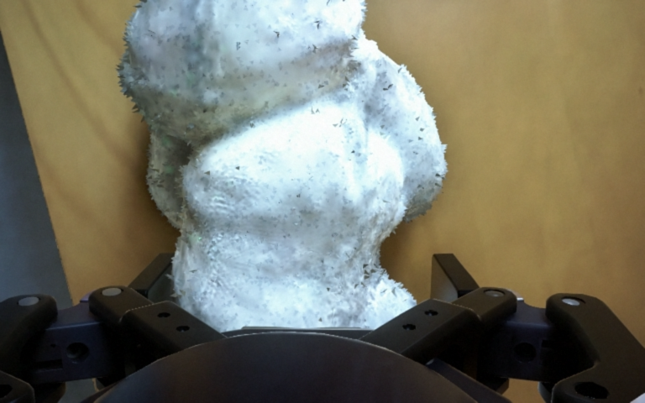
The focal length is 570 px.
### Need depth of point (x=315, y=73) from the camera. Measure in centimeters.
Roughly 16.2 cm from the viewpoint.

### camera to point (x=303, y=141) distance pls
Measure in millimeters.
I'd estimate 159 mm.

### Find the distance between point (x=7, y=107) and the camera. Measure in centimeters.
I'd say 44.1 cm.

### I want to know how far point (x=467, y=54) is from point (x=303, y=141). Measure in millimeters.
Straight line: 98 mm.

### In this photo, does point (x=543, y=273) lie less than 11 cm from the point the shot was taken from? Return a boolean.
false

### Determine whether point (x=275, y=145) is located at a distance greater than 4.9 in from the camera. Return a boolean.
true

